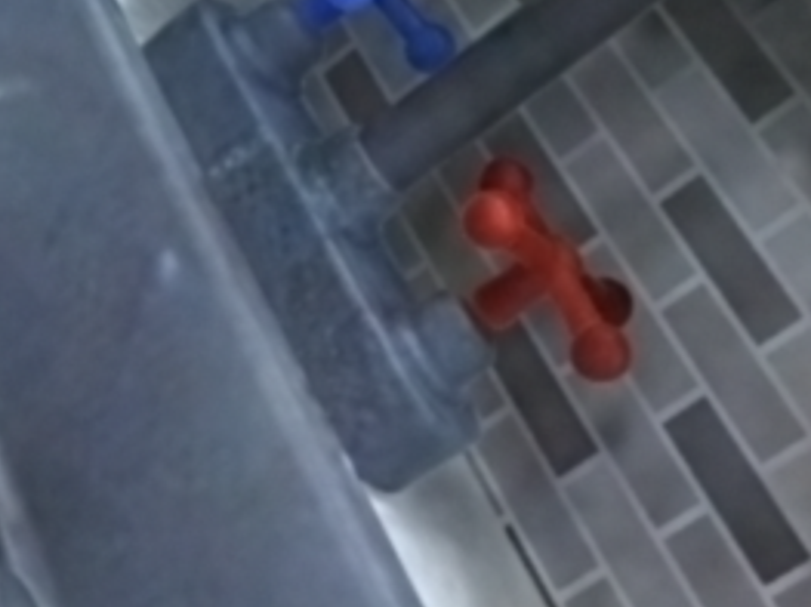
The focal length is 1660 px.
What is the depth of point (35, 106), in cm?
40.0
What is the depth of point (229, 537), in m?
0.338
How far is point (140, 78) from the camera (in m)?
0.394
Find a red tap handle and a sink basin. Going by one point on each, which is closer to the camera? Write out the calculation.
Red tap handle: at (550, 260), depth ≈ 34.4 cm
Sink basin: at (60, 257), depth ≈ 38.3 cm
Comparison: 34.4 < 38.3
Closer: red tap handle
